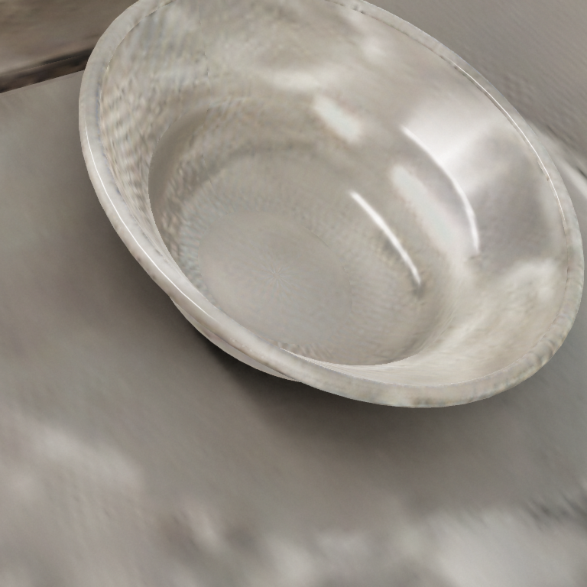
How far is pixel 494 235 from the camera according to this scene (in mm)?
470

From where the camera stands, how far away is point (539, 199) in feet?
1.543

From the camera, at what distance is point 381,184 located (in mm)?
489

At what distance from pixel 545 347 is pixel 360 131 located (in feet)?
0.291

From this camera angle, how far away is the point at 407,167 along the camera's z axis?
484mm

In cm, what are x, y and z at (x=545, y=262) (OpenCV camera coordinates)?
(6.3, -0.8, 45.8)

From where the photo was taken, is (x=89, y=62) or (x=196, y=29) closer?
(x=89, y=62)

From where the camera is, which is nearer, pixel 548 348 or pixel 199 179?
pixel 548 348

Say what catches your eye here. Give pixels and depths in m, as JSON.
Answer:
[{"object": "steel bowl", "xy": [295, 225], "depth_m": 0.484}]

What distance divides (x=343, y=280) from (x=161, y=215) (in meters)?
0.052

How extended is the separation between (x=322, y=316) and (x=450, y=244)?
0.039m

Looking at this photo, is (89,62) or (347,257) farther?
(347,257)

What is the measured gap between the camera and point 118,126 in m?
0.429

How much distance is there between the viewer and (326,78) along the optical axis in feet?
1.584

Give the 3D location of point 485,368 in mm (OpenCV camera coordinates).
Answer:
(45, 17, 425)

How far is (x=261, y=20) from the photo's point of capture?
0.473 m

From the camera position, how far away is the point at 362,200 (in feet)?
1.611
